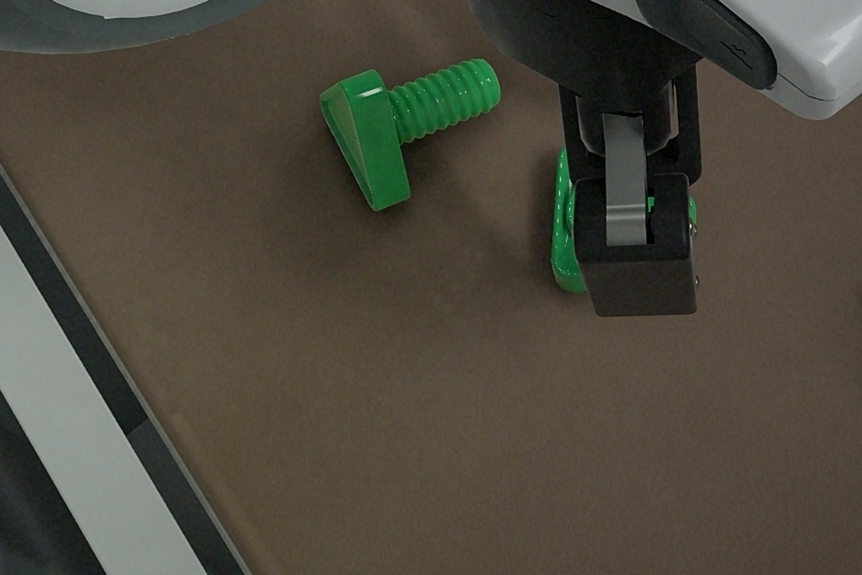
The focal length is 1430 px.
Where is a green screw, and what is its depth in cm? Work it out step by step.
Location: (346, 110)
Endpoints: (343, 154), (497, 78)
Apparent size = √((497 - 343)² + (154 - 78)²) = 172 px
Real size ≈ 6.1 cm
Distance from the camera = focal length × real size / apparent size = 1430 × 6.1 / 172 = 50.7 cm
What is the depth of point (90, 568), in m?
0.809
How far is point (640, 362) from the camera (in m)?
0.467
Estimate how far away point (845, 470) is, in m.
0.440
